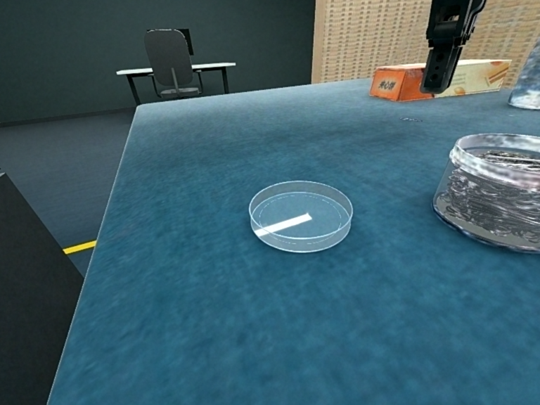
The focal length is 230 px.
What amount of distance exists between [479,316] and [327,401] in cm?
6.6

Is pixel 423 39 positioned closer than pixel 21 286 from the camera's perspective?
No

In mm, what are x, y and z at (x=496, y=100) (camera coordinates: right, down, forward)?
(377, -169, 383)

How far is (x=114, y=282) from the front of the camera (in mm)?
108

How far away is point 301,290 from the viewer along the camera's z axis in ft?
0.325

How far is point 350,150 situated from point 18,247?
1.130 ft

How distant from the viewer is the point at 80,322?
0.303 feet

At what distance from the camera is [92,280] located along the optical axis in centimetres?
11.0

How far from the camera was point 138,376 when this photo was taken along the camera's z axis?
0.247 ft

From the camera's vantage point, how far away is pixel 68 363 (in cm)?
8.0

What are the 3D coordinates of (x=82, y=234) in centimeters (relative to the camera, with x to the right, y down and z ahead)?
(-109.7, 18.7, 134.7)

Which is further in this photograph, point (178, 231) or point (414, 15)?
point (414, 15)

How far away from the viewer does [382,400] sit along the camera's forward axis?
0.067 meters

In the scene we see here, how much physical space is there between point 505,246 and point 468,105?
0.369 m

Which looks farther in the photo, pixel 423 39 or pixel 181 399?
pixel 423 39

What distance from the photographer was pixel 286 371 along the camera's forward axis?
0.074 m

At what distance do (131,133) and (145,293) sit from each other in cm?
31.1
